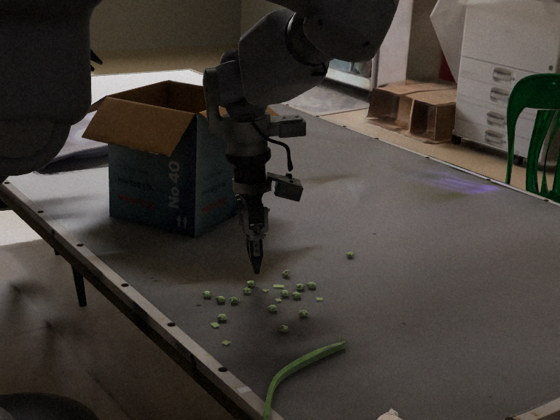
- How far into the scene is the surface at x=135, y=124, counting from the camera (meters)?
- Approx. 1.56 metres
- please estimate depth for the surface at x=250, y=127
(in meters)
- Approx. 1.29 metres
- Guess how far the surface at x=373, y=290 is from the lens. (in meters)
- Approx. 1.42 metres
- Tell which is farther away: the surface at x=39, y=393 or the surface at x=469, y=411.
- The surface at x=39, y=393
- Depth to the surface at x=372, y=409, please. (in meters)
- Approx. 1.08 metres
- Estimate the distance that separates the surface at x=135, y=124 and the surface at x=250, y=127. (in meters)
- Approx. 0.34 metres
- depth from camera for the surface at x=398, y=383
(in meters)
- Approx. 1.14 metres
- dist the surface at x=372, y=409 to the surface at x=39, y=393 (meters)?
- Approx. 0.80 metres
